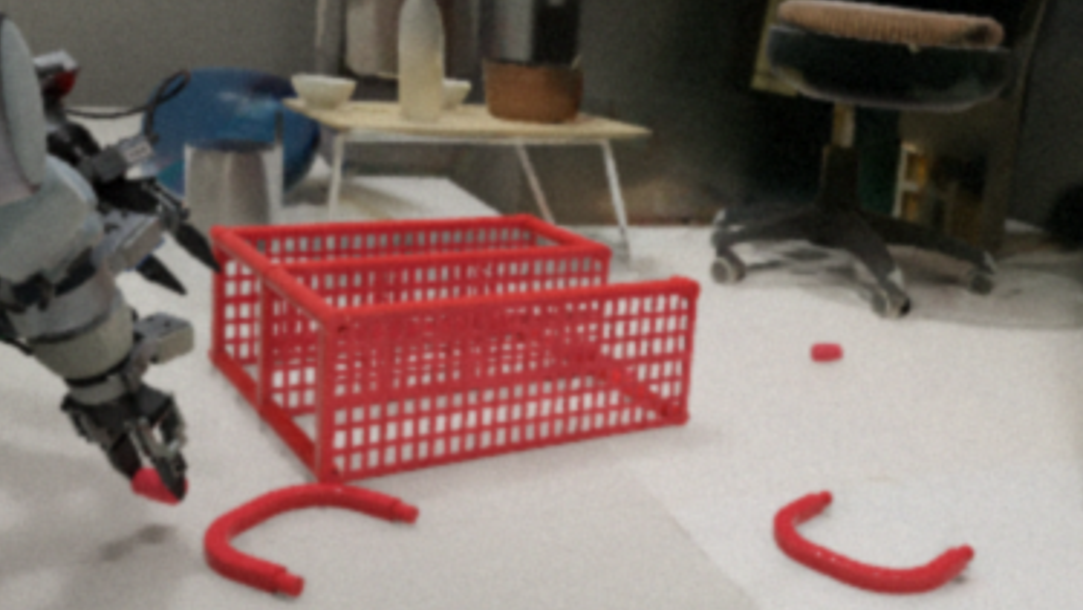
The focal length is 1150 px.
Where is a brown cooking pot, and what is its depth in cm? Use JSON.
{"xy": [529, 105], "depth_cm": 203.1}
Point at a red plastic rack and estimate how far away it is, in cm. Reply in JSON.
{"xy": [437, 313], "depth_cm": 116.6}
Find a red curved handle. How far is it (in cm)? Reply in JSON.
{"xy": [916, 576], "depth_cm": 101.5}
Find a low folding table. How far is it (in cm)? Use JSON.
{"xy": [495, 131], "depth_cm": 191.3}
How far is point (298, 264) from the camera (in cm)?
127.5
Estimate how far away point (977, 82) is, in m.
1.953
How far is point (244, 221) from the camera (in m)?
2.028
